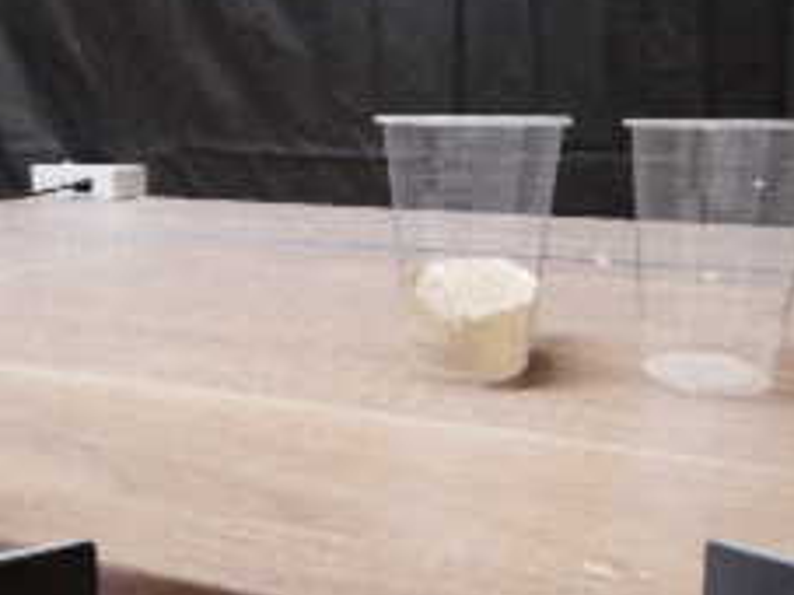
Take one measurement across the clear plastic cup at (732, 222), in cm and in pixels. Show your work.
True size ≈ 12.6 cm
Edge pixels: (732, 119), (732, 395)
Size in the image = 395 − 119 = 276 px
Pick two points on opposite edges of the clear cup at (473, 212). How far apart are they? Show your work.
True size ≈ 12.4 cm
Edge pixels: (473, 116), (473, 381)
Size in the image = 381 − 116 = 265 px
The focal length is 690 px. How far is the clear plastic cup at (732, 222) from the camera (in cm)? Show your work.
Distance from the camera = focal length × true size / size in the image = 690 × 12.6 / 276 = 31.5 cm
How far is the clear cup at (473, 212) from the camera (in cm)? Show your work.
Distance from the camera = focal length × true size / size in the image = 690 × 12.4 / 265 = 32.3 cm
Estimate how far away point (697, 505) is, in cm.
23.1
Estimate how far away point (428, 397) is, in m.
0.317
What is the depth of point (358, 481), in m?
0.244
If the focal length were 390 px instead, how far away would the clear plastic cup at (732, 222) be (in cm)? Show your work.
Distance from the camera = focal length × true size / size in the image = 390 × 12.6 / 276 = 17.8 cm
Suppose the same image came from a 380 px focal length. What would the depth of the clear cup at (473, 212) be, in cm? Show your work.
Distance from the camera = focal length × true size / size in the image = 380 × 12.4 / 265 = 17.8 cm
